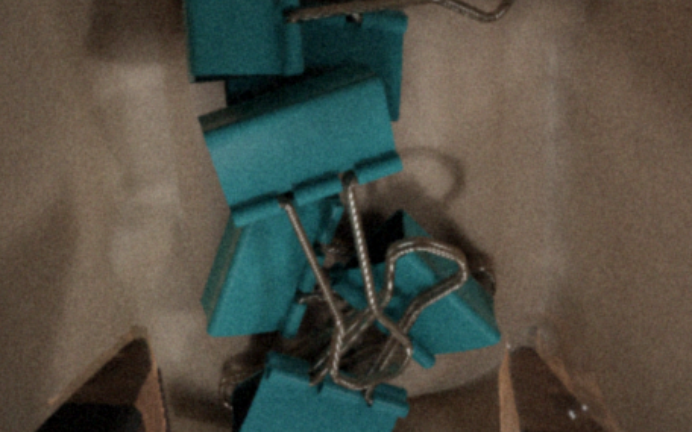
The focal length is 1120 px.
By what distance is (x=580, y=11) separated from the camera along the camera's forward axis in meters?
0.172

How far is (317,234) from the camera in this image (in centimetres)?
17.9

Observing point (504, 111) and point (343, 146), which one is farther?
point (504, 111)

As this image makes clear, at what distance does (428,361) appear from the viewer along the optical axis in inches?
7.45

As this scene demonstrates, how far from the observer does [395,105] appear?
0.165 meters

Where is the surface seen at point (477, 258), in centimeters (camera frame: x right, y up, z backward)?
(2.3, -0.7, -19.3)

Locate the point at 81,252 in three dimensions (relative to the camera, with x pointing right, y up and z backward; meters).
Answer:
(-0.039, -0.005, -0.170)

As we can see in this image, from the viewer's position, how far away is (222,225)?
0.184 m

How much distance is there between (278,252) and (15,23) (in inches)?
2.11

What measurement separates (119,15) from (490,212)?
0.069 metres

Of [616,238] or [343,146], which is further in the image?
[616,238]

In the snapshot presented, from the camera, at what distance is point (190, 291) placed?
0.625 feet

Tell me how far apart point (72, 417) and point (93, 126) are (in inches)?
3.35

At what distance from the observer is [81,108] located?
0.168 m

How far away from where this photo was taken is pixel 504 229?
0.193 metres

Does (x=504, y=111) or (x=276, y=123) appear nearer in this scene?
(x=276, y=123)

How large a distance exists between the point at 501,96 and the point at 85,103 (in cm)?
6.5

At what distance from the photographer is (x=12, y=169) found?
0.148 m

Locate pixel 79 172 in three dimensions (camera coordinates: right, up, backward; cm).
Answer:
(-3.9, 0.7, -16.8)

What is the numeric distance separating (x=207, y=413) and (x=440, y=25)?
80 millimetres

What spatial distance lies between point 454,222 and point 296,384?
0.038 metres
